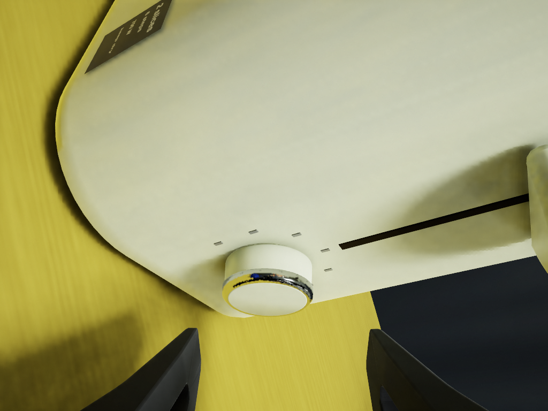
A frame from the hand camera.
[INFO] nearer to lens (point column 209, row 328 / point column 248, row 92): point column 248, row 92
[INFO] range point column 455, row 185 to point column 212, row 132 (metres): 0.06
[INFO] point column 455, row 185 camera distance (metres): 0.09
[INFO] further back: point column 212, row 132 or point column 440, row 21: point column 212, row 132
